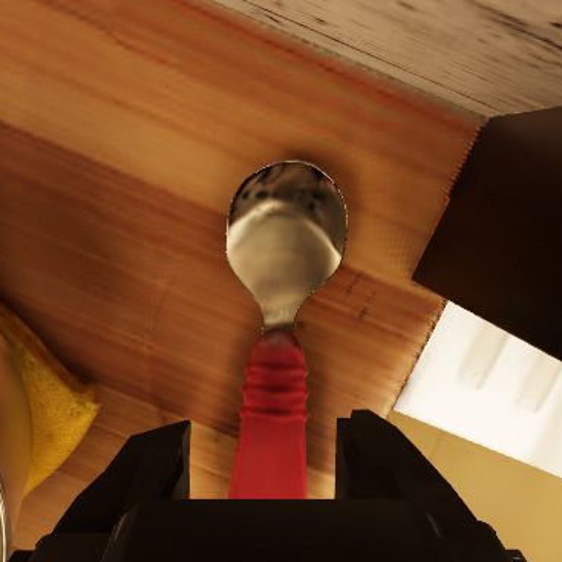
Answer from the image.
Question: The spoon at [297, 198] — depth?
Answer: About 14 cm.

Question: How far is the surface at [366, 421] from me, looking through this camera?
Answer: About 11 cm.

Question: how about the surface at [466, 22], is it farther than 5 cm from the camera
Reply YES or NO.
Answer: YES.

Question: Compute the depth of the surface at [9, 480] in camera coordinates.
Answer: About 12 cm.

